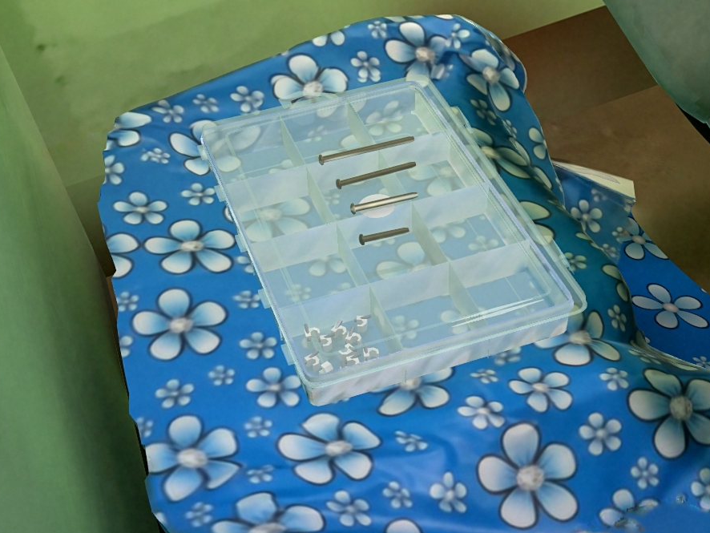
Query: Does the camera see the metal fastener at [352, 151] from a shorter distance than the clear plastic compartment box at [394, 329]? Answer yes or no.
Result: no
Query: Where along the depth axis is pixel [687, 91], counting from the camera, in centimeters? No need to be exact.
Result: 48 centimeters
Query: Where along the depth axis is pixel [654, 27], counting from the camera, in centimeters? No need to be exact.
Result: 48 centimeters
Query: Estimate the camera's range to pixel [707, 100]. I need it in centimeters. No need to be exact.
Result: 48 centimeters
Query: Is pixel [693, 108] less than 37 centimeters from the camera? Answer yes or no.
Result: no
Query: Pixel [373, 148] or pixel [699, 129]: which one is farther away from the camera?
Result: pixel [373, 148]
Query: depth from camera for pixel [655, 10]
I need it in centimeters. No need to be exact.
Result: 48 centimeters
